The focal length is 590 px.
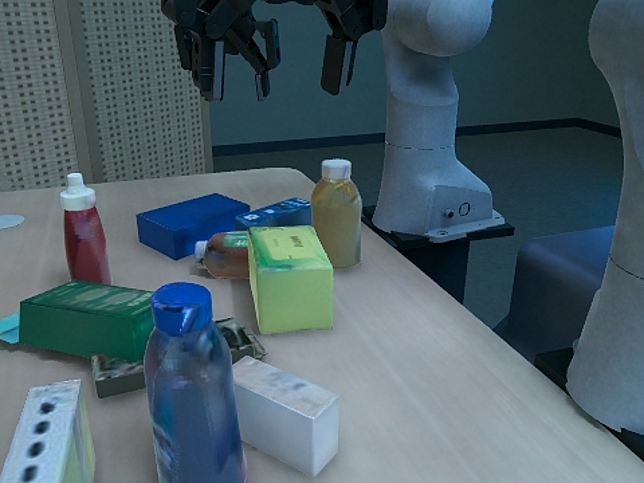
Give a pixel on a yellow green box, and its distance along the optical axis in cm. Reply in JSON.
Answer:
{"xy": [283, 266], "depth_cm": 65.7}

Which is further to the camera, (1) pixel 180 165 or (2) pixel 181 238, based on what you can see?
(1) pixel 180 165

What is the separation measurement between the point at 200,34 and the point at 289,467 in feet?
1.135

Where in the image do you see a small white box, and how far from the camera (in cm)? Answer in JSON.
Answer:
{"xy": [306, 427], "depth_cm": 46.2}

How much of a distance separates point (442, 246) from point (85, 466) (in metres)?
0.659

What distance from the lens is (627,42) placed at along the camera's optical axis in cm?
47.7

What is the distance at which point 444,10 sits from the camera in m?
0.762

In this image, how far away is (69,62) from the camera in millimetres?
1404

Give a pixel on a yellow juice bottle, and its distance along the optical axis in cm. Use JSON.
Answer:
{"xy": [338, 209], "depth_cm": 80.7}

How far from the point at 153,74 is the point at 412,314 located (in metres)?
1.213

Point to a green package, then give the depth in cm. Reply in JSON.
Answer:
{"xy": [61, 325], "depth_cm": 61.8}

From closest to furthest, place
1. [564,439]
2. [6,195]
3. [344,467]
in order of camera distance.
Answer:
[344,467]
[564,439]
[6,195]

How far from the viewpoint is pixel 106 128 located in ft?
5.046

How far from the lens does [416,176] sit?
0.920 meters

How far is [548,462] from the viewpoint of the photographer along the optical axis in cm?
49.9

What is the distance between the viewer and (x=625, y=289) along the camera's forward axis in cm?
50.5

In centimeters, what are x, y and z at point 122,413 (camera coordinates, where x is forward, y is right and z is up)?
(55.2, -18.7, -16.2)

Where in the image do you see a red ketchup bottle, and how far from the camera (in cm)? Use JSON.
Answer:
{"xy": [93, 251], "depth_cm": 73.0}

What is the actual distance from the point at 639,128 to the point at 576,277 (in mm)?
353

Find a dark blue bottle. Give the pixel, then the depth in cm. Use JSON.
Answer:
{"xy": [172, 364], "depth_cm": 39.6}

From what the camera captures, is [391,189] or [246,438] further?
[391,189]

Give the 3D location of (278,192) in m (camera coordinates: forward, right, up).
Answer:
(1.181, -0.088, 0.098)

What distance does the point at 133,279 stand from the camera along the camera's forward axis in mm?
814
